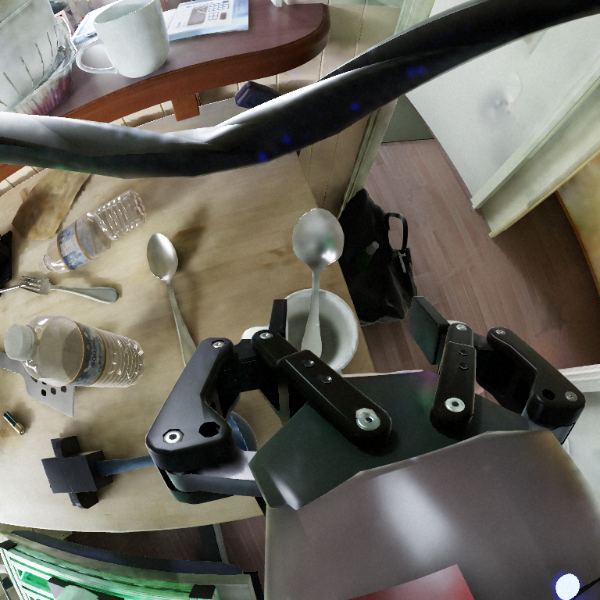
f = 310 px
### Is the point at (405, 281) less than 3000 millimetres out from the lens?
yep

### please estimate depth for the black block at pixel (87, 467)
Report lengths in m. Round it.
Maybe 0.27 metres.

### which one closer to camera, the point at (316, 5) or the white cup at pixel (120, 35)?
The nearer one is the white cup at pixel (120, 35).

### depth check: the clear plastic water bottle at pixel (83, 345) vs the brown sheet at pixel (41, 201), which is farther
Farther: the brown sheet

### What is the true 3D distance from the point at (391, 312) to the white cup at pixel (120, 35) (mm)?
1004 millimetres

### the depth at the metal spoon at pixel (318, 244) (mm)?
Its depth is about 257 millimetres.

